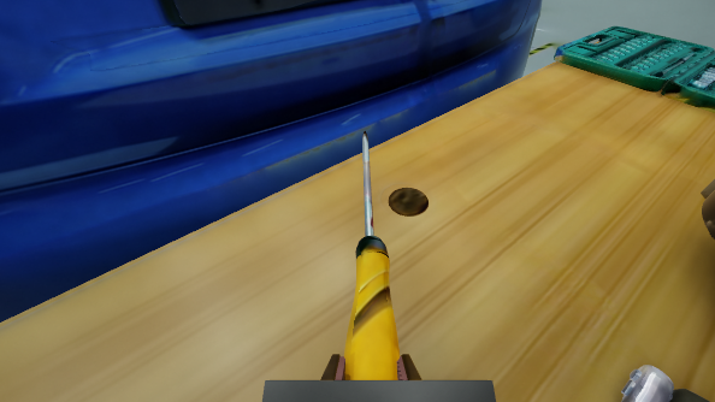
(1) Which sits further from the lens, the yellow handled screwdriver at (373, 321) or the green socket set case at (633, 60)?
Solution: My answer is the green socket set case.
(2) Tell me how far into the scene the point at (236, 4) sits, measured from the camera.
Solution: Depth: 40cm.
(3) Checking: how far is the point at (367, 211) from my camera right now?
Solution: Approximately 23cm.
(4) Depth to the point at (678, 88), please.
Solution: Maybe 47cm.
